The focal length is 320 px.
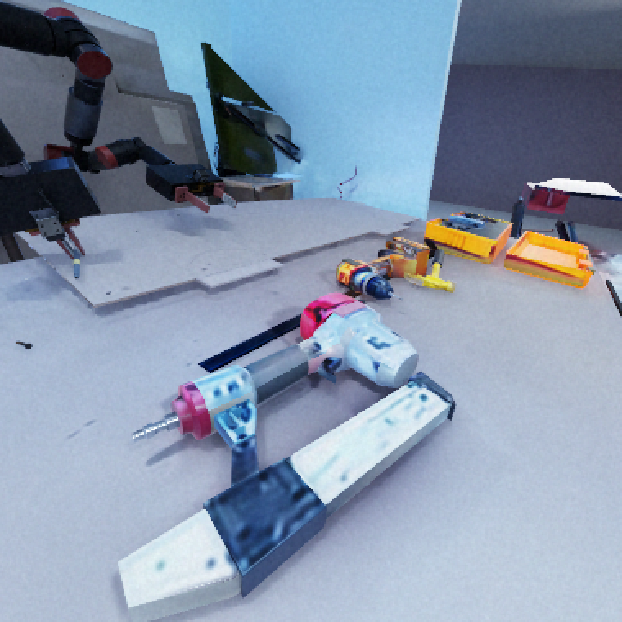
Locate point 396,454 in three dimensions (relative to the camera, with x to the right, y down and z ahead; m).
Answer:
(0.093, 0.139, 0.322)

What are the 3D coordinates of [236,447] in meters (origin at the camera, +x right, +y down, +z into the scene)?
(-0.057, 0.118, 0.322)

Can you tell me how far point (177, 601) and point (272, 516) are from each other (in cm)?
6.6

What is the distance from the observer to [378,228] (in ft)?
3.641

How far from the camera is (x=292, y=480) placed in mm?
291

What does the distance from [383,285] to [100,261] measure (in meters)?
0.564

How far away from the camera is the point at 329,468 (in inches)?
11.81

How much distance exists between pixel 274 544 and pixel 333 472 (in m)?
0.067

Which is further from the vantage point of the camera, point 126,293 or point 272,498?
point 126,293

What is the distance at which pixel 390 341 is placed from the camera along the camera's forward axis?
1.359 ft

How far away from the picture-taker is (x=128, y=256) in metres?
0.750

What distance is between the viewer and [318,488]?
28.6cm

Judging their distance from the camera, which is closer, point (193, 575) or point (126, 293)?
point (193, 575)

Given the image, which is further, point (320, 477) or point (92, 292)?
point (92, 292)

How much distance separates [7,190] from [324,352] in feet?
1.775

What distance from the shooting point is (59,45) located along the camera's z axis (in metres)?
0.774

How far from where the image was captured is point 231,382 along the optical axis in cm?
36.5
